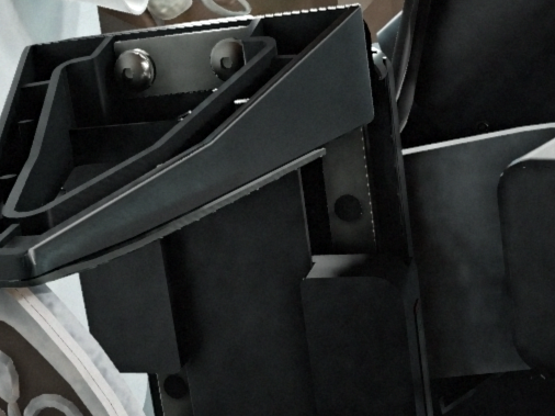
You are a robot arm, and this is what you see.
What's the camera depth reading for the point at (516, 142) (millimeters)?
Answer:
I'd estimate 187 millimetres.
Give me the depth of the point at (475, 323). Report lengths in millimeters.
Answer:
Depth: 201 millimetres.
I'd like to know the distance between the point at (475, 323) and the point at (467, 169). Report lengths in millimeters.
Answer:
I get 35 millimetres.
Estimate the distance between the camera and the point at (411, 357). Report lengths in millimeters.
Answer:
179 millimetres.
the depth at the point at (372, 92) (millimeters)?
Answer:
The point at (372, 92) sits about 162 millimetres away.
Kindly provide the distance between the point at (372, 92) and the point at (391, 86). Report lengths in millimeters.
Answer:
It comes to 23 millimetres.
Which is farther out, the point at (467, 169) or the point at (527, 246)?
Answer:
The point at (467, 169) is more distant.
